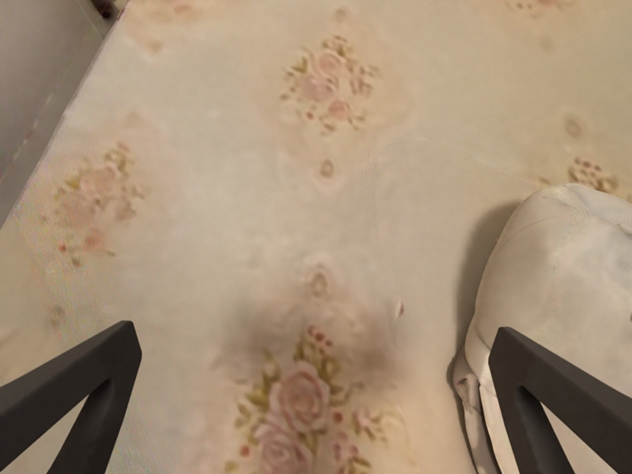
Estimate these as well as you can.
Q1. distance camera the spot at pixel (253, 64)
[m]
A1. 0.616 m

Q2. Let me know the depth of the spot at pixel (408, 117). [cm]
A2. 52.8 cm

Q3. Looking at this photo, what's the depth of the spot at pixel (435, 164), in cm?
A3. 48.8 cm

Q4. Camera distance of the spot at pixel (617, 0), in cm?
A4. 58.3 cm

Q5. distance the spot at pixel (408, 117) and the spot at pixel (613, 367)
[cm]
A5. 37.5 cm

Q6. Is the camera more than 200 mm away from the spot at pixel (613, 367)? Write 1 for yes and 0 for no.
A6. 1

